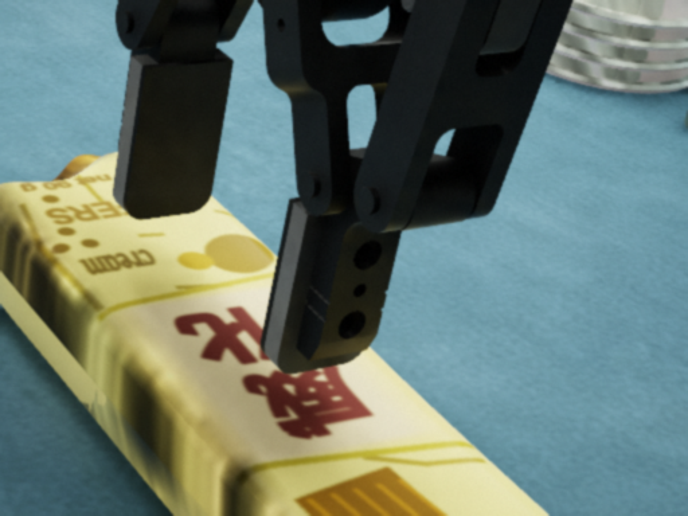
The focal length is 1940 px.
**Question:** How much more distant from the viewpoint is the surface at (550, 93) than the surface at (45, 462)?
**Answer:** 23.0 cm.

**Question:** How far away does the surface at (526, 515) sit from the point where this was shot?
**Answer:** 38.5 cm.

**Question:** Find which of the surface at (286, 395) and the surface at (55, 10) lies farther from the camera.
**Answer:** The surface at (55, 10).

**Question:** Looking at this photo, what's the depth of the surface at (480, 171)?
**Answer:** 35.4 cm.

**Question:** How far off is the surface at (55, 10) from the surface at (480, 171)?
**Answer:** 30.2 cm.

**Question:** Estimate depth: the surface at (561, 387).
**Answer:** 47.6 cm.

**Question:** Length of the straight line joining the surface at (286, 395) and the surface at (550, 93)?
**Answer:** 26.1 cm.

